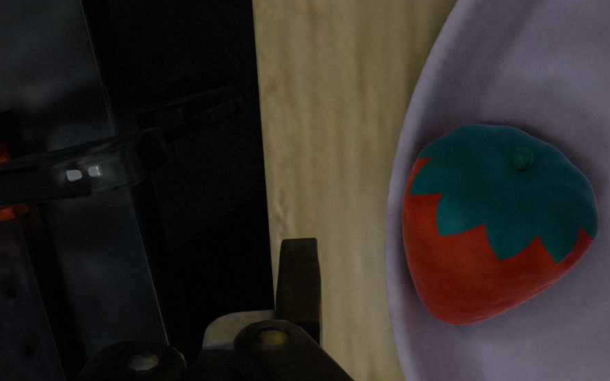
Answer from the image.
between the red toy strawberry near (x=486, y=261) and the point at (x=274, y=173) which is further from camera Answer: the point at (x=274, y=173)
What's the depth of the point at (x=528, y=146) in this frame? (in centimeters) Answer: approx. 19 cm
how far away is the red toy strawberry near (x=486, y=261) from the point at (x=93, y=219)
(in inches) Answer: approx. 7 in
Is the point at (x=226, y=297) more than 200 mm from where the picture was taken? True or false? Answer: true
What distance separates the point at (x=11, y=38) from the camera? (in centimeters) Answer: approx. 30 cm
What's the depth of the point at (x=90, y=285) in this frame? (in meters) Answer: approx. 0.32 m
